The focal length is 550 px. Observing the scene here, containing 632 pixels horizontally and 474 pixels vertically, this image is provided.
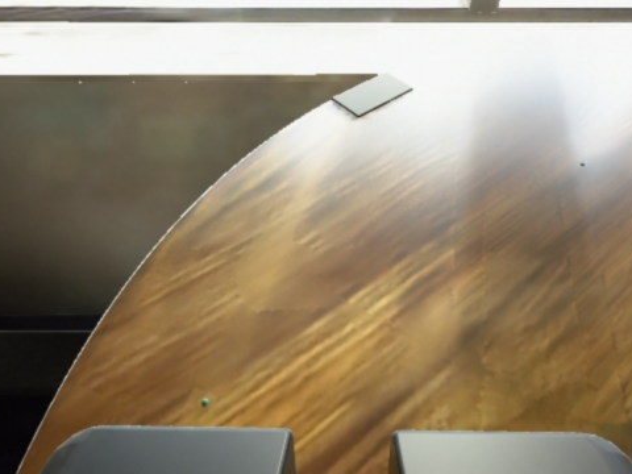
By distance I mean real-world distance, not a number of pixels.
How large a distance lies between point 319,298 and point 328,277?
0.013 m

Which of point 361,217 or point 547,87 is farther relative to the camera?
point 547,87

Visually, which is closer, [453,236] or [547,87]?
[453,236]

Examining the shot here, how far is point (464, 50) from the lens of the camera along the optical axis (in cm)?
40.9

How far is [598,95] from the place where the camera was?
1.211ft

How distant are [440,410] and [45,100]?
768 millimetres

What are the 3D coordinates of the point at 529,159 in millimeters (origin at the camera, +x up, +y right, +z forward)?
(46, 128, 325)

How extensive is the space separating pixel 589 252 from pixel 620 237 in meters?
0.022

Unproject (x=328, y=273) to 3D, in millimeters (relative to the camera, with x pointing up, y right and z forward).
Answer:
(-18, 6, 271)

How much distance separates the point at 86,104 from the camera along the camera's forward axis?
805 mm

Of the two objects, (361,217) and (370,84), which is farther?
(370,84)

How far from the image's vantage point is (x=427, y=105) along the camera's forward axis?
1.190 feet

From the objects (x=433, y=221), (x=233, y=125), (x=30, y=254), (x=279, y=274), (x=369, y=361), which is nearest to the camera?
(x=369, y=361)

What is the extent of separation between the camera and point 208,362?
0.786 feet

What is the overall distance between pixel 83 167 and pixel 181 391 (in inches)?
29.64

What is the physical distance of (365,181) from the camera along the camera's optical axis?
0.315 meters

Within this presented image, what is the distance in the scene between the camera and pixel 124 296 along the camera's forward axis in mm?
264

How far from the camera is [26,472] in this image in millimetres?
211

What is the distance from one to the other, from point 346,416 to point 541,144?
0.214 m

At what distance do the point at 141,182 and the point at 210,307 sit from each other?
70.8cm

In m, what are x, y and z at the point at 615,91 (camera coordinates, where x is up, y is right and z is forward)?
(0.100, 0.207, 0.372)

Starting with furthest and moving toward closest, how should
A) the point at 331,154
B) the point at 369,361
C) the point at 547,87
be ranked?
the point at 547,87 → the point at 331,154 → the point at 369,361

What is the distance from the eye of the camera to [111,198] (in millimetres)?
944
